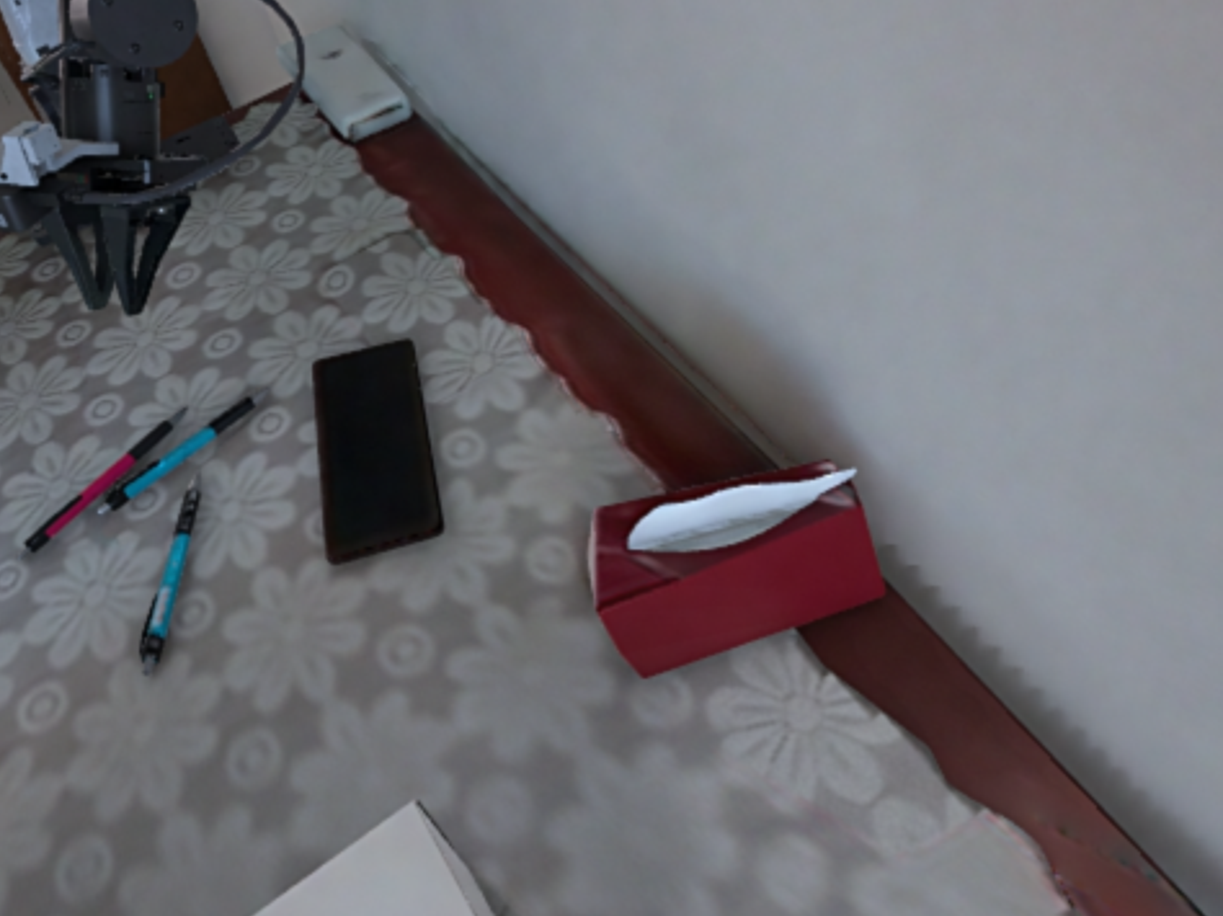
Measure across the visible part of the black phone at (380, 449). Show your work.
Physical span: about 7.5 cm
Edge pixels: (317, 460), (430, 441)
Span in pixels = sqrt((430 - 317)^2 + (460 - 441)^2) = 115 px
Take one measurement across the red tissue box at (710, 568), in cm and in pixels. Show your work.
Physical span: about 14.2 cm
Edge pixels: (593, 600), (869, 526)
Span in pixels = sqrt((869 - 593)^2 + (600 - 526)^2) = 286 px
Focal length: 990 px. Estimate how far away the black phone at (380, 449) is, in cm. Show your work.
Depth = focal length * physical span / span in pixels = 990 * 7.5 / 115 = 64.6 cm
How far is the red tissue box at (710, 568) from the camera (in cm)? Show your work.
Depth = focal length * physical span / span in pixels = 990 * 14.2 / 286 = 49.2 cm
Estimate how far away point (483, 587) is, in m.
0.570
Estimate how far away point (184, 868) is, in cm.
49.5
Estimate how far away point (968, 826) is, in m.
0.440
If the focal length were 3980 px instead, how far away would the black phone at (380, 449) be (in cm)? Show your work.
Depth = focal length * physical span / span in pixels = 3980 * 7.5 / 115 = 259.6 cm
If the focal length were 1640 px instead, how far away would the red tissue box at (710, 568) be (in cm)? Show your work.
Depth = focal length * physical span / span in pixels = 1640 * 14.2 / 286 = 81.4 cm
